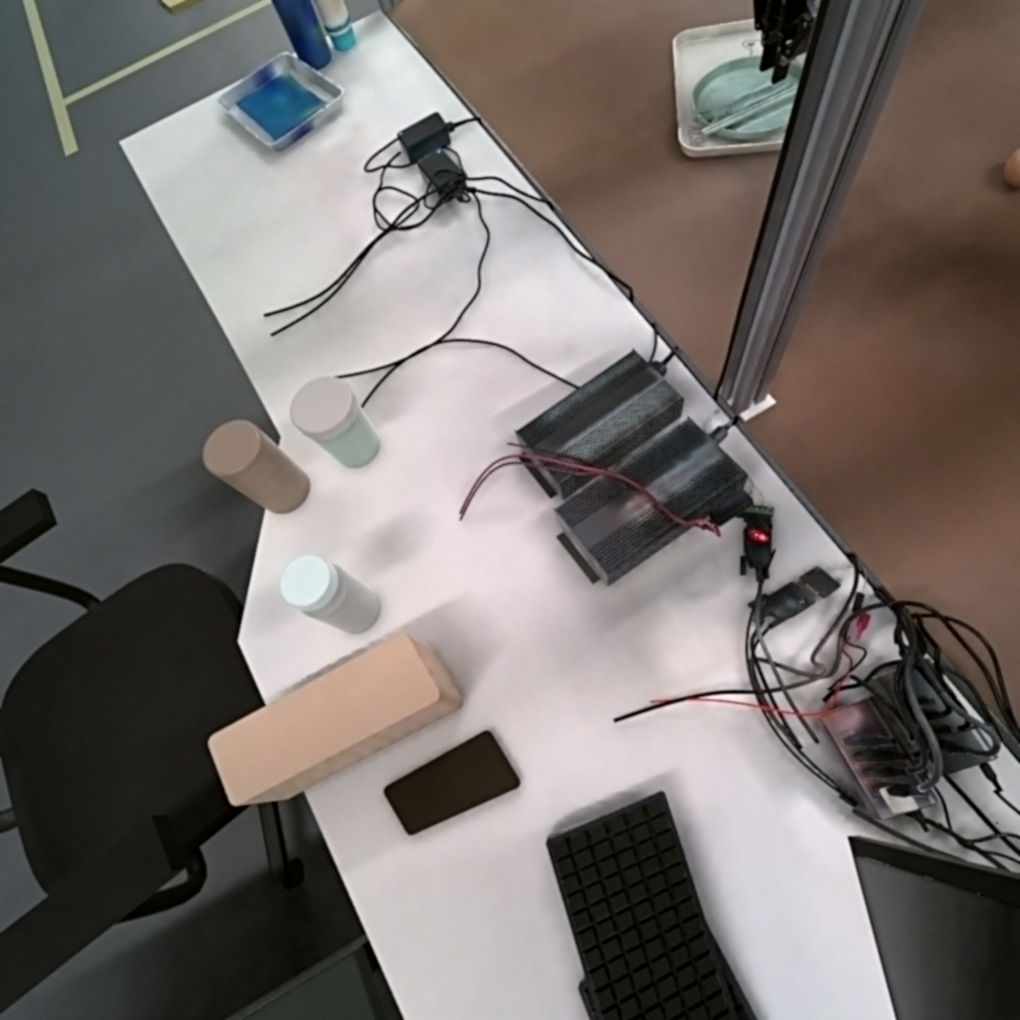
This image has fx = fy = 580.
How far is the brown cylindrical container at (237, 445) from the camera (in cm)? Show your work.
True span: about 14.1 cm
Edge pixels: (211, 434), (306, 497)
Span in the image = sqrt((306 - 211)^2 + (497 - 434)^2) = 114 px
Depth = focal length * true span / span in the image = 580 * 14.1 / 114 = 71.7 cm
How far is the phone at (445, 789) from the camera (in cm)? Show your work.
True span: about 13.0 cm
Edge pixels: (397, 817), (505, 756)
Span in the image = sqrt((505 - 397)^2 + (817 - 756)^2) = 124 px
Depth = focal length * true span / span in the image = 580 * 13.0 / 124 = 60.8 cm
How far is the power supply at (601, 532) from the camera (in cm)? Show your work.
True span: about 11.7 cm
Edge pixels: (569, 555), (650, 499)
Span in the image = sqrt((650 - 569)^2 + (555 - 499)^2) = 98 px
Depth = focal length * true span / span in the image = 580 * 11.7 / 98 = 69.2 cm
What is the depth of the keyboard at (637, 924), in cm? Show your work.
True span: about 11.7 cm
Edge pixels: (575, 944), (701, 904)
Span in the image = sqrt((701 - 575)^2 + (944 - 904)^2) = 132 px
Depth = focal length * true span / span in the image = 580 * 11.7 / 132 = 51.4 cm
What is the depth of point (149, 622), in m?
1.048
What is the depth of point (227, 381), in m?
1.899
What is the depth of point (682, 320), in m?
0.797
